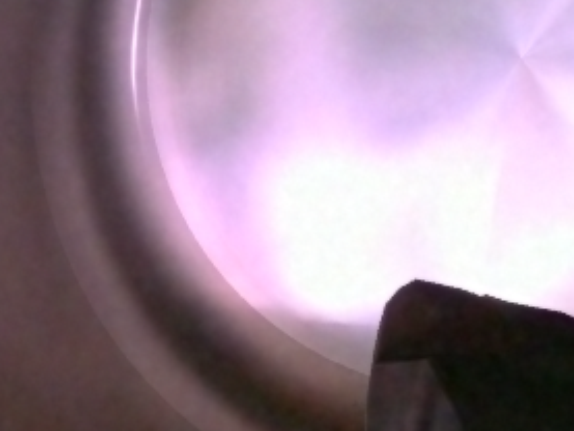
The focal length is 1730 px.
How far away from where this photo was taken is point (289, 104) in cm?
17.9

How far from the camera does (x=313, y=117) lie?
180 mm

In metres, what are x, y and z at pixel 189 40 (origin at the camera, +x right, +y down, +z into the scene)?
(-0.010, -0.018, 0.176)

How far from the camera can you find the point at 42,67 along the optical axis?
0.550 ft

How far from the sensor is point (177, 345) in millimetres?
183

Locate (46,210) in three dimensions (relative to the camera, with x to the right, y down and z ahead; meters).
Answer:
(-0.024, -0.001, 0.170)

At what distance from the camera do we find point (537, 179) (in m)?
0.185

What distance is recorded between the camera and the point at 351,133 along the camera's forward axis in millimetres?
181

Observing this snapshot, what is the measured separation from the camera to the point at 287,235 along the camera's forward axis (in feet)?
0.605

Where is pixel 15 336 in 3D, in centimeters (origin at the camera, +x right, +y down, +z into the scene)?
(-2.5, 1.1, 15.5)

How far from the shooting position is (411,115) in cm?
18.1

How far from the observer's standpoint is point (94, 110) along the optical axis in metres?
0.175
